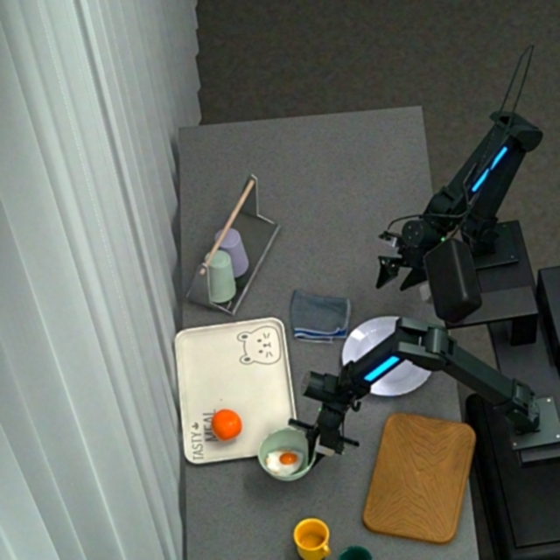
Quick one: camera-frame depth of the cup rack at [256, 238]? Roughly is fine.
4.4 meters
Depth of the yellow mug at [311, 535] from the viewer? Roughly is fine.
3.9 meters
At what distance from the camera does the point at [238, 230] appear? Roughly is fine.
4.4 meters
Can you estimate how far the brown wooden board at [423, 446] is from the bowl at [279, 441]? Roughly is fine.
0.3 meters
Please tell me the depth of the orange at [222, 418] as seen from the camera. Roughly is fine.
4.1 meters
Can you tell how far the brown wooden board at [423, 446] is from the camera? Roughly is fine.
4.0 meters
